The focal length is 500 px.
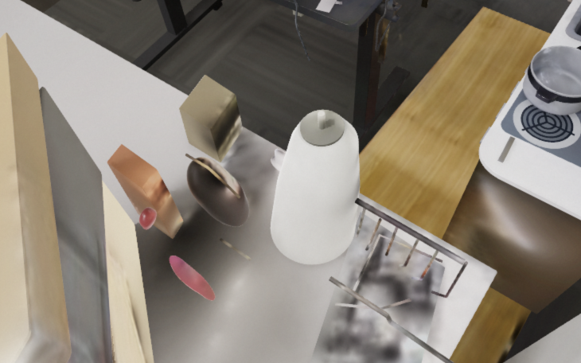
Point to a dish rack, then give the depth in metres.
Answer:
(408, 229), 0.456 metres

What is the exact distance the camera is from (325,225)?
0.485 meters

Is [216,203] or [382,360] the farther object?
[216,203]

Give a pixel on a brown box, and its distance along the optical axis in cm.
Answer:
[149, 185], 49.6 cm

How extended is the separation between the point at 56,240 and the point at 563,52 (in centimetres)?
93.8

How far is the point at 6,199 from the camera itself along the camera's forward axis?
0.888 ft

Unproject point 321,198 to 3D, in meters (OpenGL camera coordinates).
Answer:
(0.028, -0.015, -0.445)

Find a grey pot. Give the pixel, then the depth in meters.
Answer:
(556, 82), 0.943 meters

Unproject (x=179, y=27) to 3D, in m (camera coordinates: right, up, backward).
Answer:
(-0.486, 0.675, -2.179)

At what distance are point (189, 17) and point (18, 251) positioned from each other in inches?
85.02

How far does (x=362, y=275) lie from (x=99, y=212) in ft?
0.926

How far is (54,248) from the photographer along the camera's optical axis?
0.300m

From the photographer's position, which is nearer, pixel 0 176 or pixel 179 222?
pixel 0 176

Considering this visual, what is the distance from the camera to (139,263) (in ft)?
1.891

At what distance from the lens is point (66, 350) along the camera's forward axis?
0.267m

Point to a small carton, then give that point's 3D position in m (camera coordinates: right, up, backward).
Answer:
(209, 103), at (-0.098, 0.094, -0.602)

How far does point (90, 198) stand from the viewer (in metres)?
0.444

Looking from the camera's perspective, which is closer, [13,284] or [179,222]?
[13,284]

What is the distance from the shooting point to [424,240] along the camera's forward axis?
1.476ft

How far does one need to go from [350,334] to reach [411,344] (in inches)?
2.47

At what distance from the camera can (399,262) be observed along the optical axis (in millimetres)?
556

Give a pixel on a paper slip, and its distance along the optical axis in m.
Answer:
[325,6], 1.178 m
